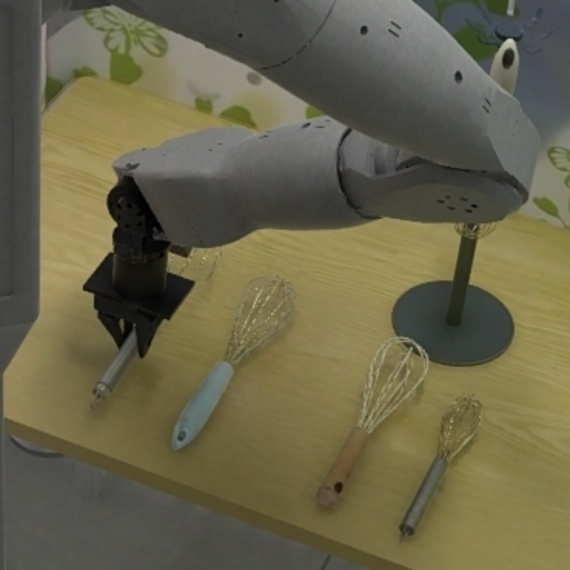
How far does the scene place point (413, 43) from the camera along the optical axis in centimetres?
154.1

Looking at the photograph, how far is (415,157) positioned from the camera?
1.695 metres

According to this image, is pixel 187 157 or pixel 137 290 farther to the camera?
pixel 137 290

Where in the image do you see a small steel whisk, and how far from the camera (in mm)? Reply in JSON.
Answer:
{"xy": [442, 462], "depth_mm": 2109}

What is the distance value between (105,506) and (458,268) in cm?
98.7

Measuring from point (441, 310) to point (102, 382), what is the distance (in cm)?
43.2

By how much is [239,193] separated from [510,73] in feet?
1.098

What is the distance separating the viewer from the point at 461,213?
1.747 meters

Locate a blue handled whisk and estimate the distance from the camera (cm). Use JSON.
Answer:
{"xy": [194, 421], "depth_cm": 212.8}

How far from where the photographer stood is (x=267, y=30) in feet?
4.805

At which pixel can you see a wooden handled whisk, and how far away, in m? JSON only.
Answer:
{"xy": [358, 435], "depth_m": 2.119}

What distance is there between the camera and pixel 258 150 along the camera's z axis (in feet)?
6.109

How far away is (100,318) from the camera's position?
6.971 feet

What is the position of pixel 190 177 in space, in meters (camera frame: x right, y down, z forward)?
(-0.091, -0.103, 1.910)

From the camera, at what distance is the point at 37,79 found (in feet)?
3.946

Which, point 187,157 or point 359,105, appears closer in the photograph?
point 359,105

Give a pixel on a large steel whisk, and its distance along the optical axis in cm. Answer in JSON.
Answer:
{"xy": [131, 345], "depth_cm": 216.0}

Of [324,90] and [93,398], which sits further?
[93,398]

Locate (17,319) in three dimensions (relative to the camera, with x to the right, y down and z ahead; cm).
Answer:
(-17.9, 2.3, 132.6)

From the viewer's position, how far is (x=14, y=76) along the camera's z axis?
119.6cm

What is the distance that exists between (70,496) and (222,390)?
36.86 inches
